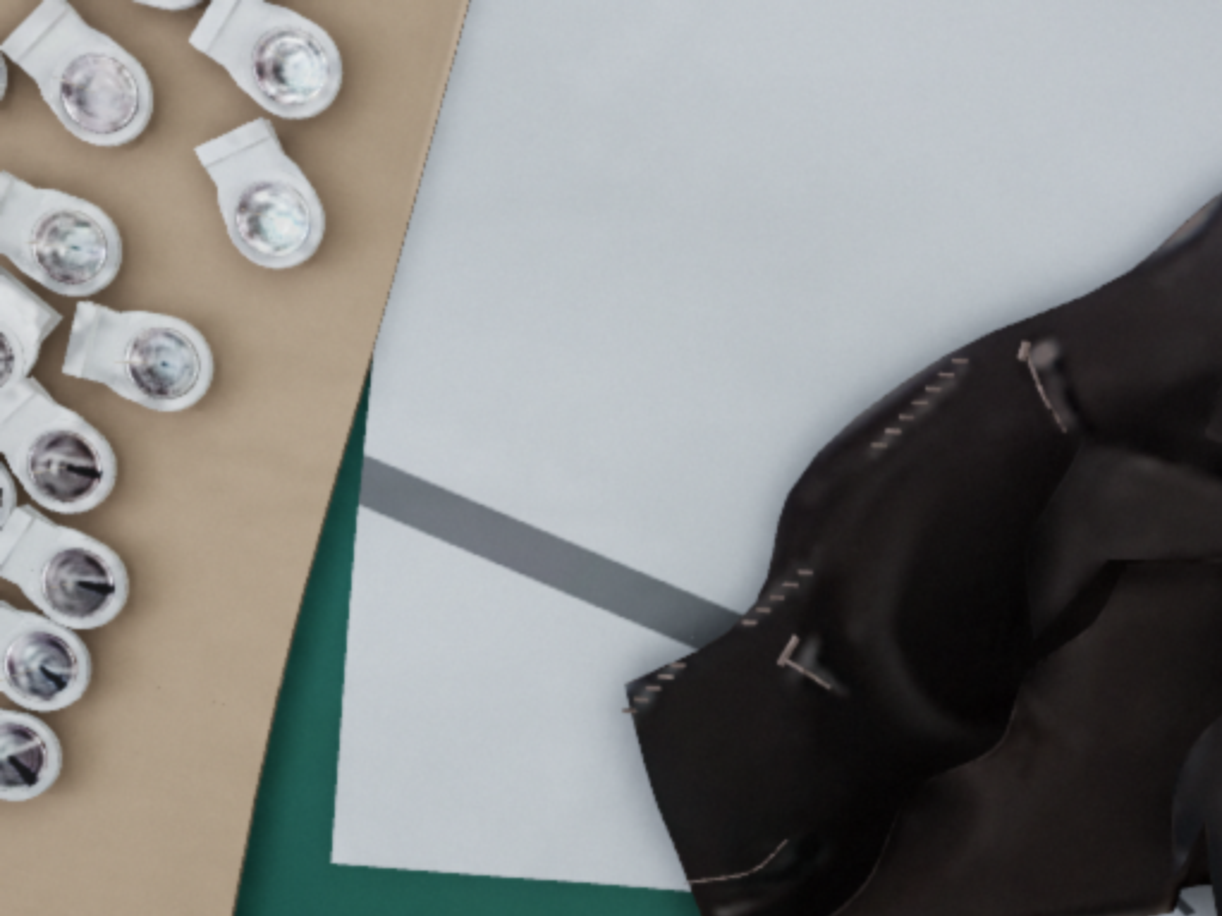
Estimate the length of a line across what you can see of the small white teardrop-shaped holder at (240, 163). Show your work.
Physical span ≈ 2.0 cm
Edges: (225, 217), (305, 177)
Span in pixels = √((305 − 225)² + (217 − 177)²) = 89 px
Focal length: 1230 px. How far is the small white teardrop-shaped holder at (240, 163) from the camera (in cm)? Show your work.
Distance from the camera = focal length × physical span / span in pixels = 1230 × 2.0 / 89 = 27.6 cm
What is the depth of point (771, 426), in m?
0.286
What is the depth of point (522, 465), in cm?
28.5
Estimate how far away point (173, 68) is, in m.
0.267
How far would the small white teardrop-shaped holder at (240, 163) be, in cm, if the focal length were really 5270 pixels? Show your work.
Distance from the camera = focal length × physical span / span in pixels = 5270 × 2.0 / 89 = 118.4 cm
